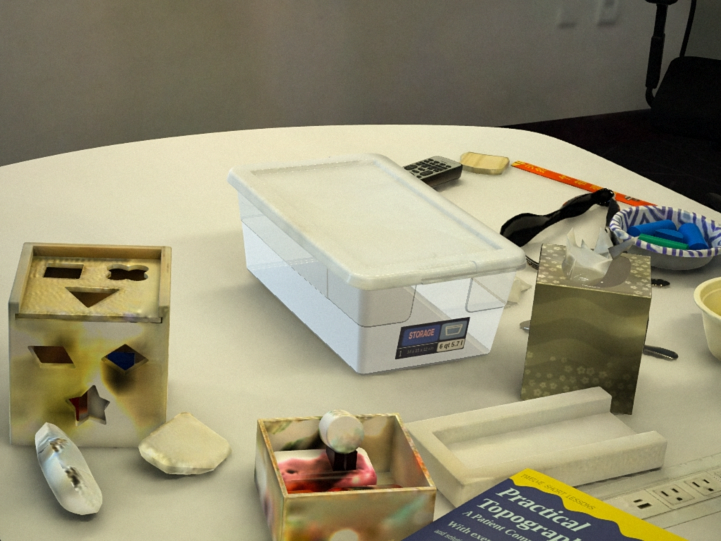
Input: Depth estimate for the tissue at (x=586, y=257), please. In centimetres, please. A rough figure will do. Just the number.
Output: 160
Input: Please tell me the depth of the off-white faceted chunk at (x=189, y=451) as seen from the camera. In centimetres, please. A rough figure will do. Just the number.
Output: 141
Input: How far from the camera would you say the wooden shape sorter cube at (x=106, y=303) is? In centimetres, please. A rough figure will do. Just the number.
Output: 143
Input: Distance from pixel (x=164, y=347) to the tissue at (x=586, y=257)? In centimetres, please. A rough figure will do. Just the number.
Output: 45
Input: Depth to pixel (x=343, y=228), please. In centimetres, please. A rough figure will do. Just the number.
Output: 167
